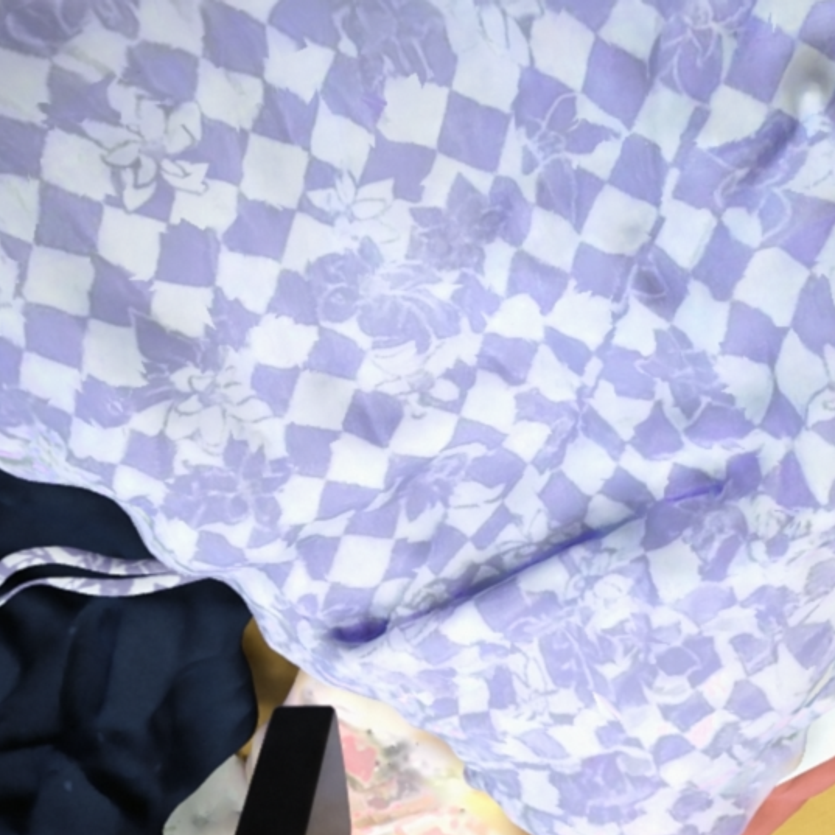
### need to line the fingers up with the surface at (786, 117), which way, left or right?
right

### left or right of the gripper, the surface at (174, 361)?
left

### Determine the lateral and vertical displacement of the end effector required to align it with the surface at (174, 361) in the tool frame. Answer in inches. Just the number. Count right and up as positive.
[-4.2, -1.3]

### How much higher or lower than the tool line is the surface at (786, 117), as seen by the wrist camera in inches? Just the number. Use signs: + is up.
1.4

